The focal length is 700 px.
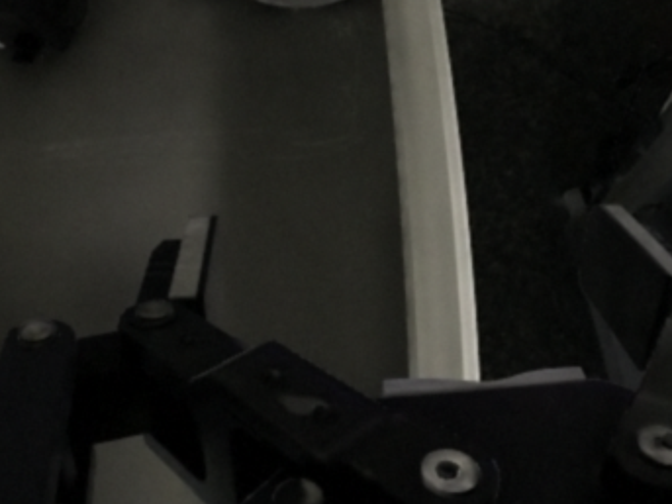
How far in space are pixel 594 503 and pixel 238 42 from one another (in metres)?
0.38

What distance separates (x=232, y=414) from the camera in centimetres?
8.7

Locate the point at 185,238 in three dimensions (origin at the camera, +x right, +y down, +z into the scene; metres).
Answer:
(-0.030, -0.003, 0.136)

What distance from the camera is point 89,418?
4.15 inches

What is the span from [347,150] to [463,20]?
886mm

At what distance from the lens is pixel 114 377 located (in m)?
0.10

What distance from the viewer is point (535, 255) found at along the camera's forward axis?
41.99 inches

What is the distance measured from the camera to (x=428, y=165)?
9.59 inches

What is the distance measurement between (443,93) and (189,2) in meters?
0.25

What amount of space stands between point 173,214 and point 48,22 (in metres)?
0.15

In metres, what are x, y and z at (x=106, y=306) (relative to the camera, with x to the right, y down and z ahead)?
(-0.128, 0.032, 0.378)

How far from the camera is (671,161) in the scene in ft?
2.07

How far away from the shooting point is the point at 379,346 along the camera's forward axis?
0.36 meters

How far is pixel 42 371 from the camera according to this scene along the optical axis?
0.302ft

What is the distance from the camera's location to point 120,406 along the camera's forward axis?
0.11 metres

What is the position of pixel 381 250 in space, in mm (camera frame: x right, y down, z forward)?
(24, -1, 373)
